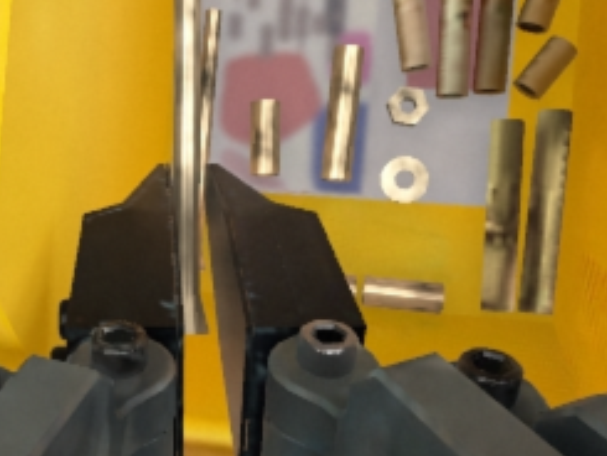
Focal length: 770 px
Which one is closer to the lens, the long gold rod seen at (189, 115) or the surface at (142, 372), in this image?
=> surface at (142, 372)
Estimate how far from the lens the surface at (462, 70) is. Answer in centimetres.
=> 22.2
Where along the depth axis is the surface at (548, 283), counting from the camera, in centimetres?
=> 21.9
Quick one: the surface at (437, 315) nearer the lens than the surface at (196, 58)? Yes or no?
=> No
farther from camera: the surface at (298, 249) or the surface at (479, 92)?
=> surface at (479, 92)
